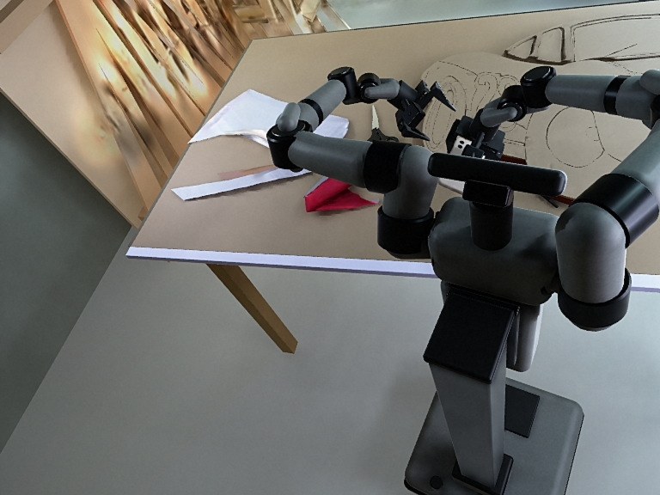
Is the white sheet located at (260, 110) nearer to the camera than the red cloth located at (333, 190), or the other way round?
the red cloth
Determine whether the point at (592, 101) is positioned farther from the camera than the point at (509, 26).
no
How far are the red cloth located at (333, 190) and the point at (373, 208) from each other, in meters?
about 0.12 m
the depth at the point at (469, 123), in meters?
about 1.09 m
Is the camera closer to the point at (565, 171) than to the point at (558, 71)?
yes
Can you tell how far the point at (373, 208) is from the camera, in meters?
about 1.28 m
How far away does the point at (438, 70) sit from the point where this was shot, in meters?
about 1.49 m
